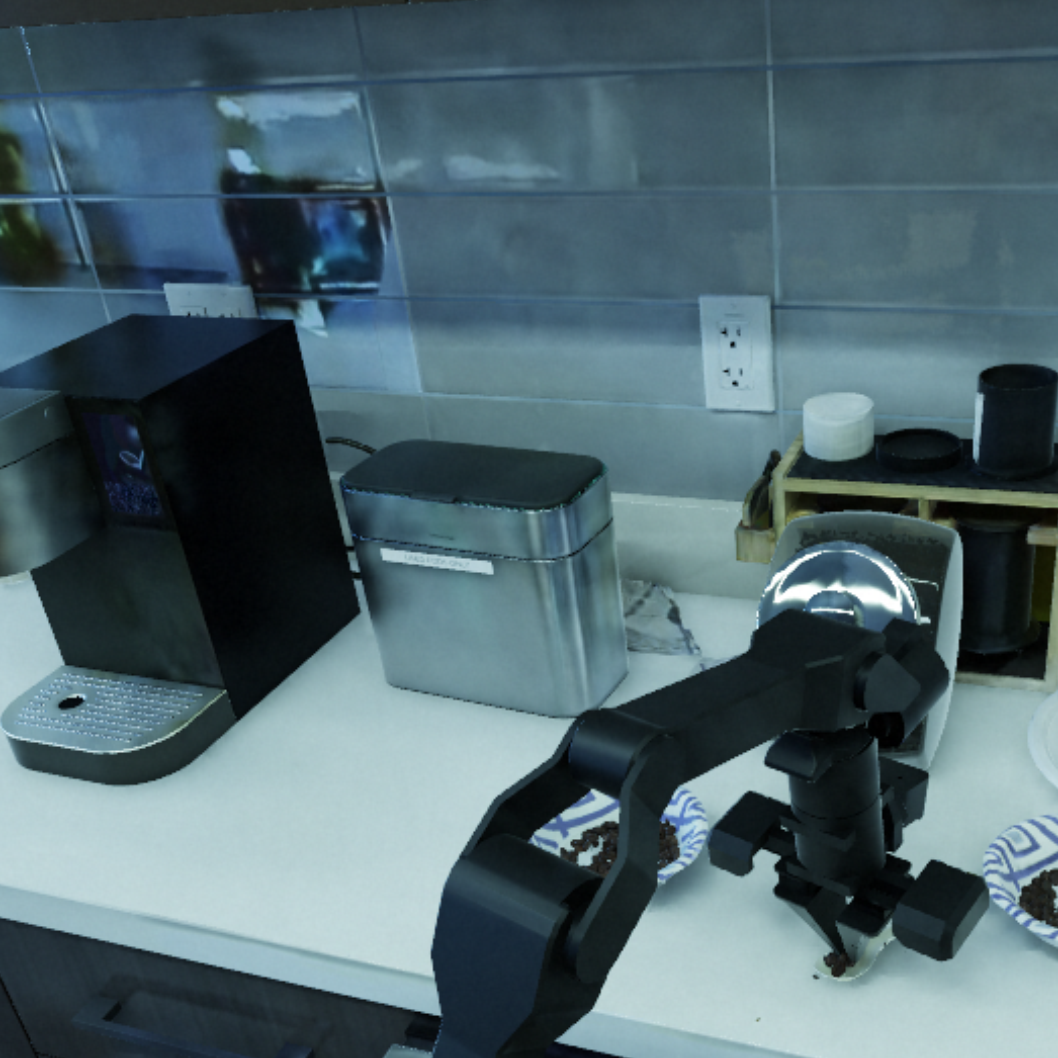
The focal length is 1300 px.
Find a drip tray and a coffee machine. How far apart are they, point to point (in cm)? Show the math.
Drip tray: at (177, 731), depth ≈ 118.7 cm
Coffee machine: at (154, 522), depth ≈ 116.0 cm
Difference across the image ≈ 18.7 cm
Depth difference = 118.7 - 116.0 = 2.7 cm
Straight-line distance = √(difference across the image² + depth difference²) = √(18.7² + 2.7²) = 18.9 cm
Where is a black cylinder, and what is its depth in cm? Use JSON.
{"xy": [1018, 397], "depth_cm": 109.3}
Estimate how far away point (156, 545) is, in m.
1.174
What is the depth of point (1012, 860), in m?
0.969
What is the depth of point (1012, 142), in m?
1.095
